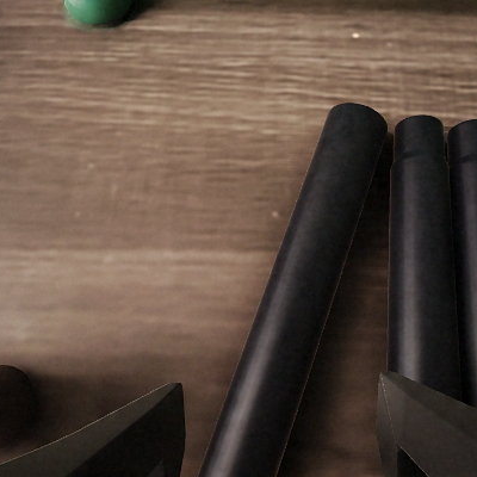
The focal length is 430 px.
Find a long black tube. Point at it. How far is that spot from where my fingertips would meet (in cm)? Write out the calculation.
Where the fingertips would meet: at (279, 407), depth ≈ 8.7 cm
Long black tube: at (270, 351), depth ≈ 13.1 cm
Ahead = object depth − fingertip depth = 13.1 − 8.7 = 4.4 cm
Right of the fingertips ≈ -0.3 cm
Down from the fingertips ≈ 0.0 cm
Straight-line distance = √(ahead² + right² + down²) = √(4.4² + (-0.3)² + 0.0²) = 4.4 cm
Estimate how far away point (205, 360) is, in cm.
15.3
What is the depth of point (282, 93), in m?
0.192
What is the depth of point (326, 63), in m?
0.198
